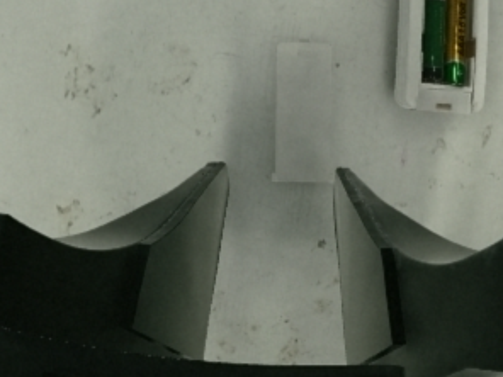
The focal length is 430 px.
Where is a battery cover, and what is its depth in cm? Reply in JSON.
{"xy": [308, 61], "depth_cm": 18.2}
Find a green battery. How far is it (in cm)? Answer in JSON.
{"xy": [429, 60], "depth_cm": 16.5}
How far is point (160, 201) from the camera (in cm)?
10.4
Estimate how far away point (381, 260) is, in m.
0.078
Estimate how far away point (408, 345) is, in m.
0.066
